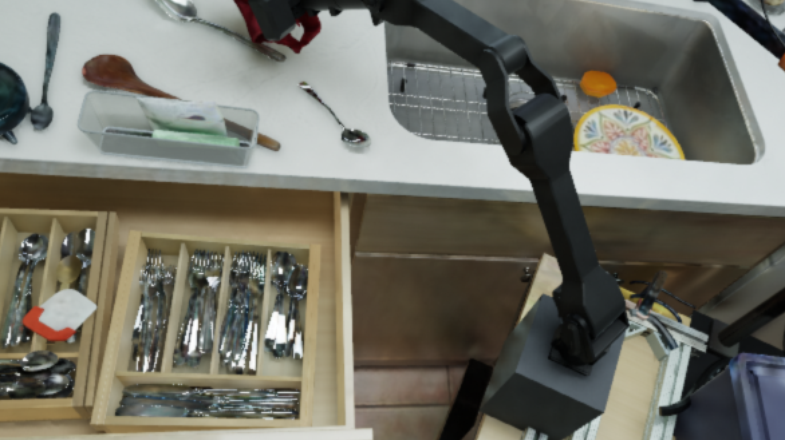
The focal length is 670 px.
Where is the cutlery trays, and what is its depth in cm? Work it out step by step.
Pixel: (173, 308)
Edges: (108, 330), (315, 346)
Size in the image = sqrt((315 - 108)^2 + (346 - 330)^2) = 208 px
Actual size ≈ 29.9 cm
Depth = focal length * actual size / size in the image = 670 * 29.9 / 208 = 96.3 cm
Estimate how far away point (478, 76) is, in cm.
152.8
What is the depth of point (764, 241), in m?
1.37
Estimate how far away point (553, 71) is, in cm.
154.9
